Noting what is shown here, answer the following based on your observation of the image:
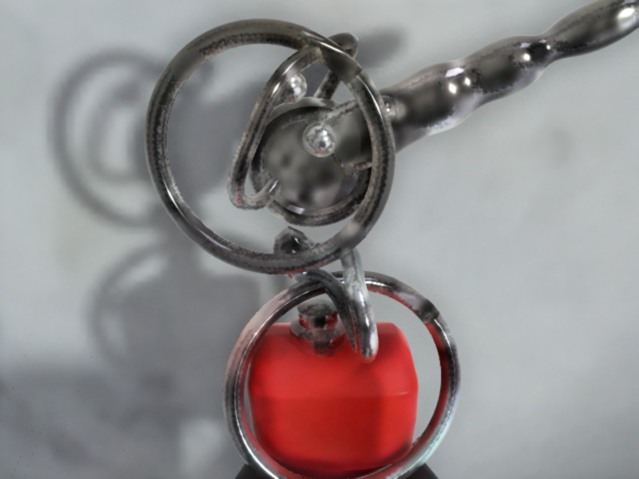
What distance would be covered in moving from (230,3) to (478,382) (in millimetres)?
79

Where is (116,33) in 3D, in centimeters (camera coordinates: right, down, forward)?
(-3.0, -3.0, 10.8)

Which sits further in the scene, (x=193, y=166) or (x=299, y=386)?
(x=193, y=166)

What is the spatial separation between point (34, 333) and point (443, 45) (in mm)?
85

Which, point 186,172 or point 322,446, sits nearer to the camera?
point 322,446

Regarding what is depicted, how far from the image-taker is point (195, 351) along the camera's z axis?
13.2 centimetres

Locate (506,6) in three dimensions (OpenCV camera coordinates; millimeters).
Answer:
(27, -34, 107)

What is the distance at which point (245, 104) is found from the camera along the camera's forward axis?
0.113 meters

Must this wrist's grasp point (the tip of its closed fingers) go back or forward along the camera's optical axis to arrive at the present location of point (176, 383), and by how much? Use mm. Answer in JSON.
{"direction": "forward", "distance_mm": 27}

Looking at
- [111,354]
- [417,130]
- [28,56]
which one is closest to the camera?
[417,130]

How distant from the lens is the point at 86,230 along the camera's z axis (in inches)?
4.79

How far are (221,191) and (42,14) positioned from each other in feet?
0.122

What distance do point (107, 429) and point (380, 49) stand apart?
86 mm

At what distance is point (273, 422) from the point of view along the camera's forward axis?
0.087 meters

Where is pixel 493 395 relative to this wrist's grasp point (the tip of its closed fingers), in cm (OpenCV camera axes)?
(3.0, -0.7, 2.8)

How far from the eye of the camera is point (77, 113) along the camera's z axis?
113 millimetres

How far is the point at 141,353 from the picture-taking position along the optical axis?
5.20 inches

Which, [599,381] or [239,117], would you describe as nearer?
[239,117]

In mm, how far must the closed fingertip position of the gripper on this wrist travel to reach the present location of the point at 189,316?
40

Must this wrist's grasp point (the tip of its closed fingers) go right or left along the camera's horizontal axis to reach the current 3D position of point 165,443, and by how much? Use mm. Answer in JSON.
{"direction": "left", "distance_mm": 31}

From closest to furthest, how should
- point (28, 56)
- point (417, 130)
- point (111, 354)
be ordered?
point (417, 130), point (28, 56), point (111, 354)

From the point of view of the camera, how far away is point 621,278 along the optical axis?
0.414 ft

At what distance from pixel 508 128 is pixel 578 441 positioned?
65 millimetres

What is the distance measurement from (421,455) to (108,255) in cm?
6.3

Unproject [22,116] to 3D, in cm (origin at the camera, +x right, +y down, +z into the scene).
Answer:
(-4.6, -1.9, 11.3)

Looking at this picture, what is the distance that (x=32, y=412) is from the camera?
137 mm

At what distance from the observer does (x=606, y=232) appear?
12.3 centimetres
